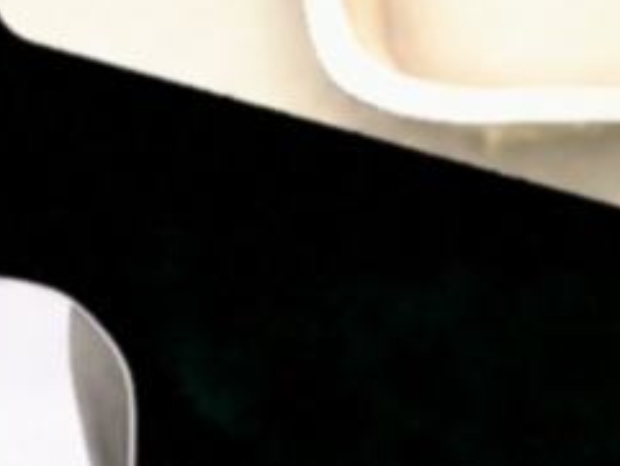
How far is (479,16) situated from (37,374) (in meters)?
0.13

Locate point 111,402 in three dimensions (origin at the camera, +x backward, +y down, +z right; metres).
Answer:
(-0.192, 0.037, -0.043)

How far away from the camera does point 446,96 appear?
16.1 cm

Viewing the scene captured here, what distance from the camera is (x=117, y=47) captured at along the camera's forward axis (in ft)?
0.71

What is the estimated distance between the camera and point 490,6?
21.1cm

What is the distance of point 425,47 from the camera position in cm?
21.0

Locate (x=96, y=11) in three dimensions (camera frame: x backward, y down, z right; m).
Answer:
(-0.217, -0.052, -0.051)

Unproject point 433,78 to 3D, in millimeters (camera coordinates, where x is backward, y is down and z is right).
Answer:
(-209, -36, 29)

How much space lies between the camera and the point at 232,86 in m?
0.21

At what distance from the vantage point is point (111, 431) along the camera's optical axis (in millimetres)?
190

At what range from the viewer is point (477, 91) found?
6.35 inches

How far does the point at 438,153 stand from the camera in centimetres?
20.9

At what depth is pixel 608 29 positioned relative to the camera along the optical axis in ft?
0.69
